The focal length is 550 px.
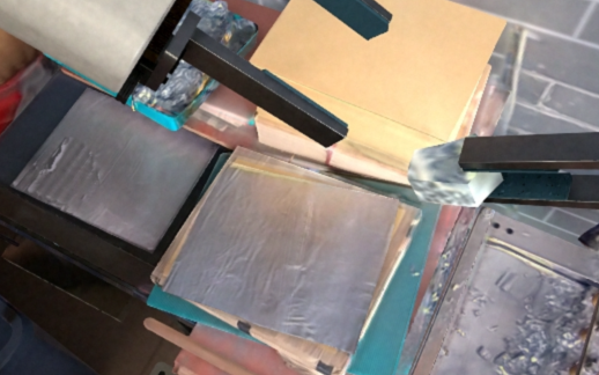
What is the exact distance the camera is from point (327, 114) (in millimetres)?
278

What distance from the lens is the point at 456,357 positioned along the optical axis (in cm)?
65.5

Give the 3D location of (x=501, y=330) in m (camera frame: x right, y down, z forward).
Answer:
(0.248, 0.176, 0.675)

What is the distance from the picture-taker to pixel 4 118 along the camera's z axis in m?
1.196

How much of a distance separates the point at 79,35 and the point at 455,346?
1.893ft

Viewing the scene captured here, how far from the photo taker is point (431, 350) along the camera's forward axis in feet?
2.097

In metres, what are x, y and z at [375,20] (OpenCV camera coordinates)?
(0.043, -0.095, 0.312)

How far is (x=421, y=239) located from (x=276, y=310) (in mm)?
191

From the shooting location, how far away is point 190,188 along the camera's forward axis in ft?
2.569

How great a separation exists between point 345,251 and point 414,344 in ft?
0.453

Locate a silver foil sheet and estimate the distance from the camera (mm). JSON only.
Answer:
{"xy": [253, 245], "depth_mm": 677}

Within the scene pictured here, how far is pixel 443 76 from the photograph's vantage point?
642 mm

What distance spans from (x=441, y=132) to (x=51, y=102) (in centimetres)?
62.2

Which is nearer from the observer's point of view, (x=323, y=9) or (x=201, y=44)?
(x=201, y=44)

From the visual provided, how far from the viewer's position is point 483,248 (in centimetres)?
70.9

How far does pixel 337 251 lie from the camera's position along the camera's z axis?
647 millimetres

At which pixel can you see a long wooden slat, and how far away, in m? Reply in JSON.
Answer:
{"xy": [182, 343], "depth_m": 0.660}

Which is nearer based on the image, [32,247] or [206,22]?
[206,22]

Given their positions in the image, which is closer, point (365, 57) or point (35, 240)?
point (365, 57)
